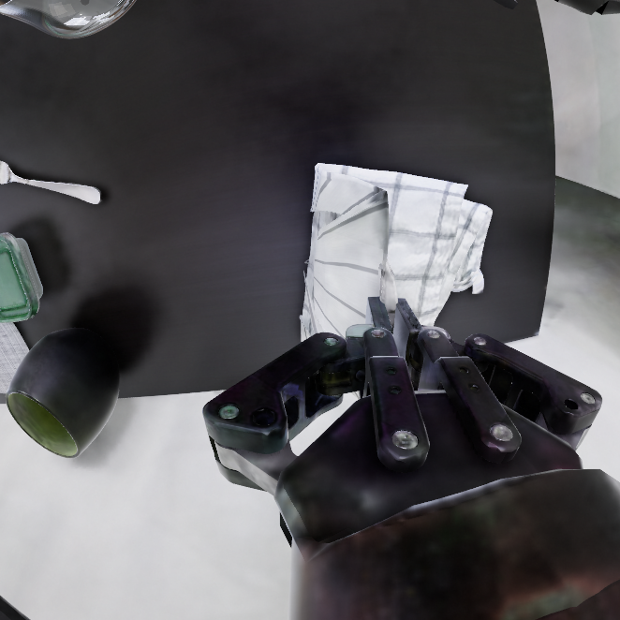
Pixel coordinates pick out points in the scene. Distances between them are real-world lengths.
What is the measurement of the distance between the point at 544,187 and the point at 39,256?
0.465 metres

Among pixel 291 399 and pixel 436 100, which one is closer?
pixel 291 399

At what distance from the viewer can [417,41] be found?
0.556 ft

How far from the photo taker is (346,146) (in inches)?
8.37

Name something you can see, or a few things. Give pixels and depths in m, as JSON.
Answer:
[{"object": "silver fork", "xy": [8, 174], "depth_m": 0.207}, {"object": "green lidded container", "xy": [32, 266], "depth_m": 0.250}]

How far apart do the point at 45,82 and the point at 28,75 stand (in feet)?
0.088

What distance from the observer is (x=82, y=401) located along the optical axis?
234 millimetres

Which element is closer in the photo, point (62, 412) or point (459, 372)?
point (459, 372)

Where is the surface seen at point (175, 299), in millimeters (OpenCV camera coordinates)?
(-117, -9, 277)

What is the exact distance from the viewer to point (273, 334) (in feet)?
0.962

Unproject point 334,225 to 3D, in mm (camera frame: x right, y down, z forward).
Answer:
(13, -46, 178)

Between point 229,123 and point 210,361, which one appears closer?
point 229,123

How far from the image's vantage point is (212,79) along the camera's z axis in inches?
7.37

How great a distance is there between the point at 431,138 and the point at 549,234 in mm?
139

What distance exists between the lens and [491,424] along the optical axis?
72mm

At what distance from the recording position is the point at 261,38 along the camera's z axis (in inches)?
6.81

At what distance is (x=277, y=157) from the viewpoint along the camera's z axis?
0.714 feet

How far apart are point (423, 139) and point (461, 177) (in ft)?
0.135
